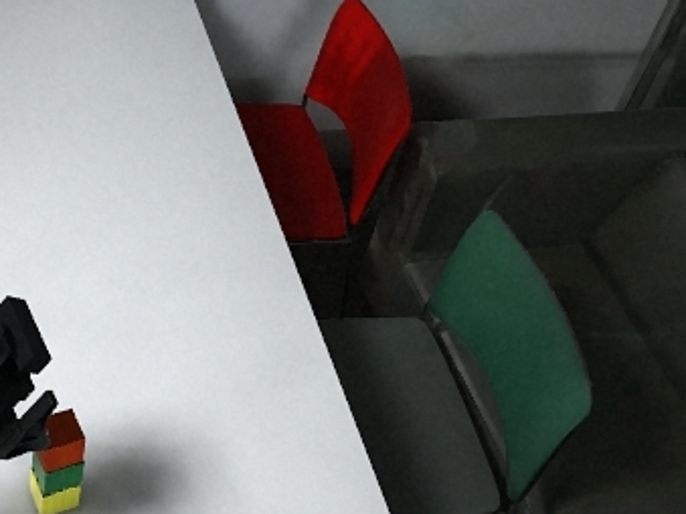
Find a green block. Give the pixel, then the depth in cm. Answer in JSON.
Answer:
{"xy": [75, 470], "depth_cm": 145.3}

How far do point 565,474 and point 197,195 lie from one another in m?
0.893

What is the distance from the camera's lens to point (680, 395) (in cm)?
239.0

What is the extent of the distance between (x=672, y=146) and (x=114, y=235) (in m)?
1.366

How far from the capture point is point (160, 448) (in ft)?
5.271

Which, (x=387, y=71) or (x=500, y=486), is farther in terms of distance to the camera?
(x=387, y=71)

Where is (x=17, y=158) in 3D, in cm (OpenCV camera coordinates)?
(-55.9, -16.9, 193.9)

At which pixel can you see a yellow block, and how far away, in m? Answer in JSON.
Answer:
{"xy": [57, 504], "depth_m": 1.489}

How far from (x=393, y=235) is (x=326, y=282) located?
429mm

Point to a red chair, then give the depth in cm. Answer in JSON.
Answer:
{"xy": [371, 61], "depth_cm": 242.7}

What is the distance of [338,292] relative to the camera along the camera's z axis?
291.0 centimetres

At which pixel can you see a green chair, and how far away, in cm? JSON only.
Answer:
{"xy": [436, 446], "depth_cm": 209.8}

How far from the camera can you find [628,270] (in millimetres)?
2562

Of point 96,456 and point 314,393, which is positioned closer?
point 96,456

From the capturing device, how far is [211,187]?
1999mm

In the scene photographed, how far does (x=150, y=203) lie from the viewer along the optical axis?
1.937 meters

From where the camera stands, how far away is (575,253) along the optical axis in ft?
8.625

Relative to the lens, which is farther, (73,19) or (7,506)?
(73,19)

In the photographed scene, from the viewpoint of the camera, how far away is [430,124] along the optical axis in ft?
7.933

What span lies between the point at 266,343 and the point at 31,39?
2.729ft

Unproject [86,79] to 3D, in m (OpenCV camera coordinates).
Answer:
(-0.486, -0.335, 2.124)
